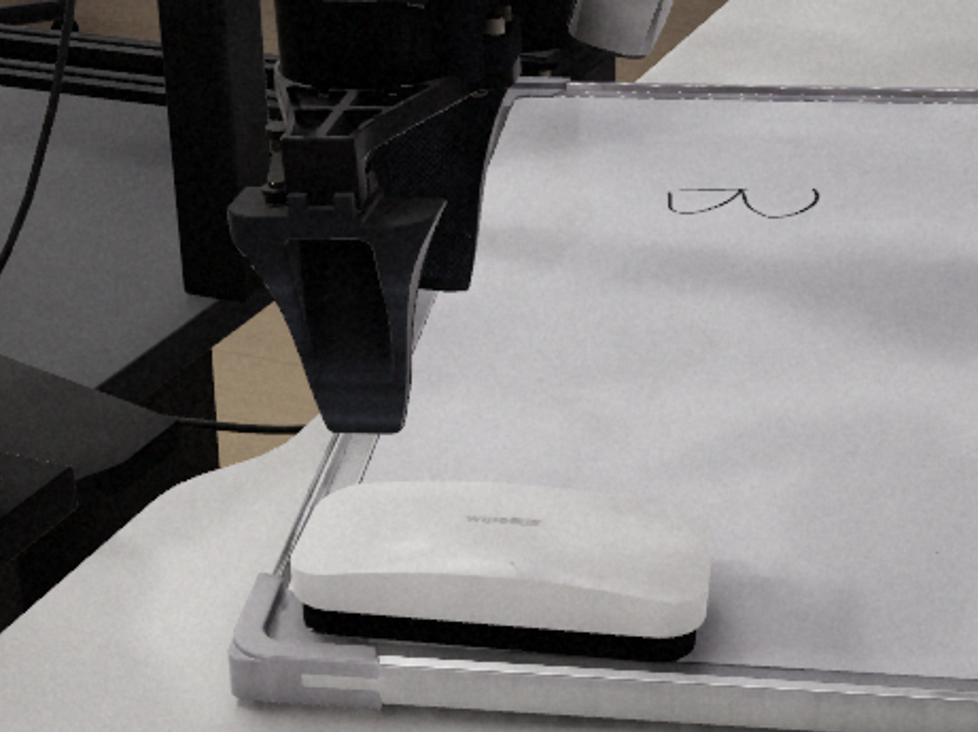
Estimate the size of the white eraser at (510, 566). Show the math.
Physical span ≈ 12.9 cm
Opposite edges: (294, 548), (708, 583)
Span in pixels = √((708 - 294)² + (583 - 548)²) = 415 px
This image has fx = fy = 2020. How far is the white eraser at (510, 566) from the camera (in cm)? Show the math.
Distance from the camera = focal length · physical span / span in pixels = 2020 · 12.9 / 415 = 62.8 cm
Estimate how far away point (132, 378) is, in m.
0.929
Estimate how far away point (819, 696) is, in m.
0.591
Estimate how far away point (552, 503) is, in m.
0.643
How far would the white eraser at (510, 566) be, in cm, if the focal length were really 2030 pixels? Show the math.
Distance from the camera = focal length · physical span / span in pixels = 2030 · 12.9 / 415 = 63.1 cm
